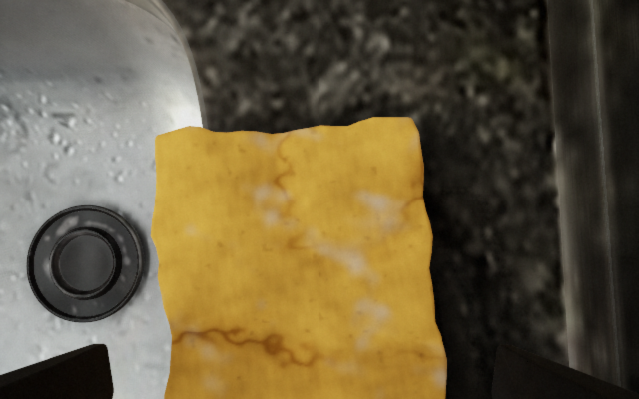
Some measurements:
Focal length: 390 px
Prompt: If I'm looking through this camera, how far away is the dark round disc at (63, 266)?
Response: 24.1 cm

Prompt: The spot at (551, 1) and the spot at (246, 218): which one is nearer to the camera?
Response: the spot at (246, 218)

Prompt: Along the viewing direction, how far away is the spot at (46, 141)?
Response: 24.6 cm

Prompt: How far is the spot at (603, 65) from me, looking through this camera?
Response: 10.5 cm

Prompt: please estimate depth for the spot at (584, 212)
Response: 10.9 cm

